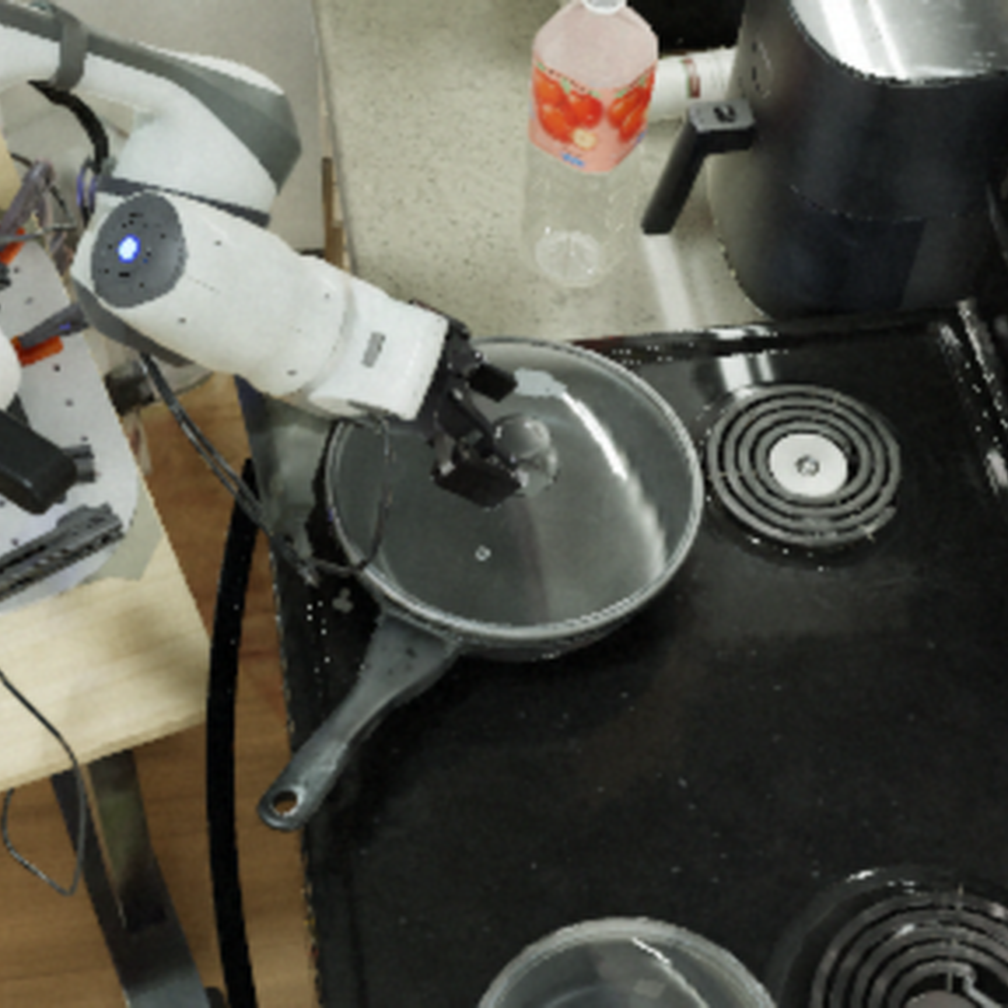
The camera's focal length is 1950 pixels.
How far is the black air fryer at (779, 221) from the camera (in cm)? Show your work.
Real size ≈ 22.4 cm
Edge pixels: (675, 136), (889, 311)
Size in the image = √((889 − 675)² + (311 − 136)²) = 276 px
Depth = focal length × real size ÷ size in the image = 1950 × 22.4 ÷ 276 = 158.3 cm
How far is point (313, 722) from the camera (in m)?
1.33
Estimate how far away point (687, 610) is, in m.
1.41
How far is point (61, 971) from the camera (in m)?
2.18
